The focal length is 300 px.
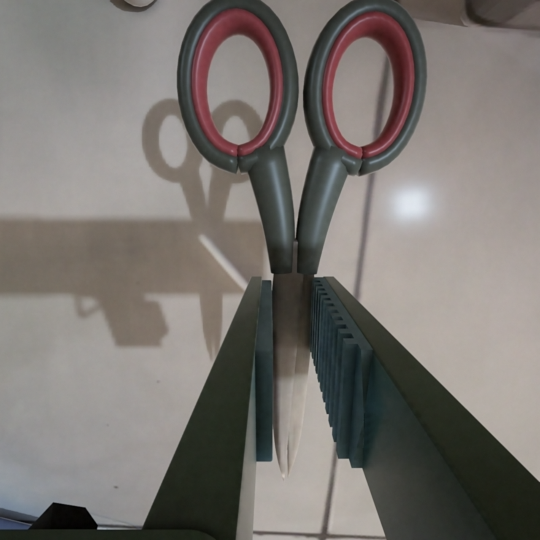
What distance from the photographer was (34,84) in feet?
0.51

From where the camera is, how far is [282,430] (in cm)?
10.4

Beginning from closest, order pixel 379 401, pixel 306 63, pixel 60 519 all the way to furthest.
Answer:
pixel 60 519, pixel 379 401, pixel 306 63

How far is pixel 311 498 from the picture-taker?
221mm

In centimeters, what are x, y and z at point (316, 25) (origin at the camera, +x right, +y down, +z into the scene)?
(2.4, -12.4, 15.0)

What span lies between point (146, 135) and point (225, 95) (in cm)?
4.8

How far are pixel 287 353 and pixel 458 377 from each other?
6.41 inches

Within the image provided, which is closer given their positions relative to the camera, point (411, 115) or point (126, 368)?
point (411, 115)

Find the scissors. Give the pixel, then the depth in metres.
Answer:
[292,348], 0.096 metres

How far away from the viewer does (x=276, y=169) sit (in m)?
0.08

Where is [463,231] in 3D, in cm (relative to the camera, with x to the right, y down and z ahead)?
(11.3, -2.3, 17.5)

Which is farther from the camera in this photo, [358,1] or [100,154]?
[100,154]

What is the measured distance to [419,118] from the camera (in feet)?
0.25

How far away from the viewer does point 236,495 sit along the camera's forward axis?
0.03 metres

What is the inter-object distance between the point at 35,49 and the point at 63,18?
0.02 meters

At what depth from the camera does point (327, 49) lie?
7.2 centimetres

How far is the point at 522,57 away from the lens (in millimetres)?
153

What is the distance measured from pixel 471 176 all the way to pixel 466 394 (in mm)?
142
